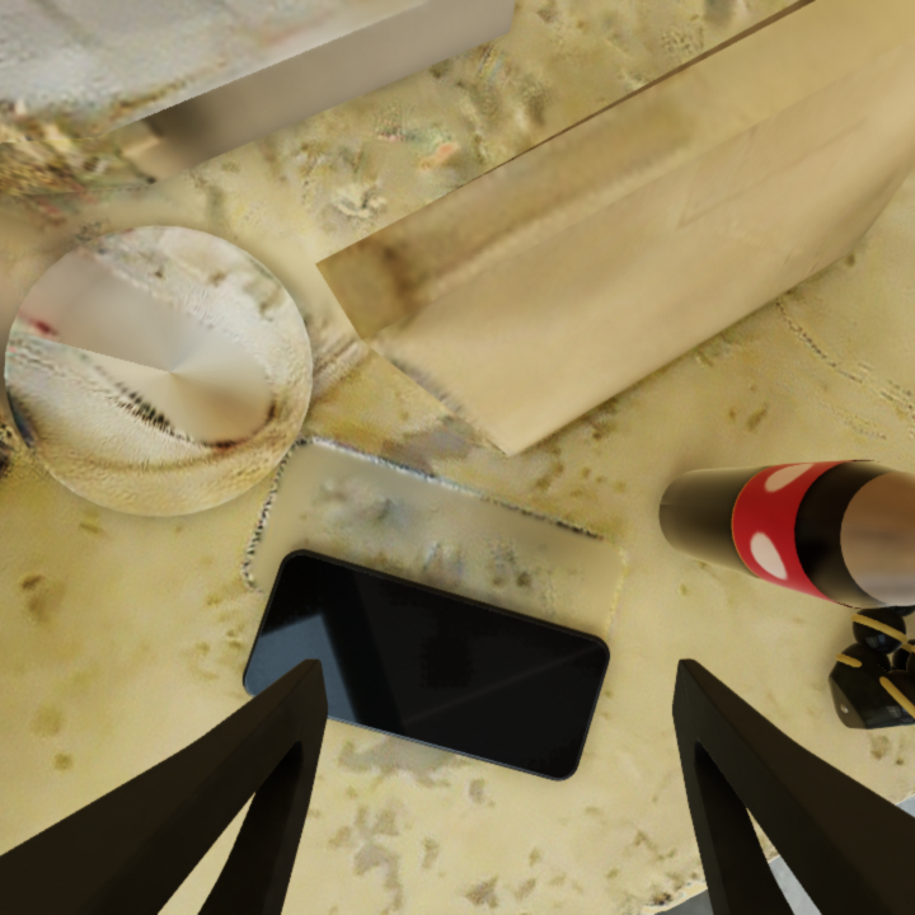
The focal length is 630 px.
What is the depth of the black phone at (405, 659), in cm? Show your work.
True size ≈ 17.8 cm
Opposite edges: (261, 617), (593, 715)
Size in the image = √((593 - 261)² + (715 - 617)²) = 346 px
Distance from the camera = focal length × true size / size in the image = 630 × 17.8 / 346 = 32.4 cm
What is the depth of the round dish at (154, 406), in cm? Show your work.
True size ≈ 14.4 cm
Opposite edges: (5, 370), (312, 370)
Size in the image = 312 - 5 = 307 px
Distance from the camera = focal length × true size / size in the image = 630 × 14.4 / 307 = 29.6 cm
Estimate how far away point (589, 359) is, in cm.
26.5
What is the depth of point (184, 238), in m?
0.32
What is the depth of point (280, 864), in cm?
10.2
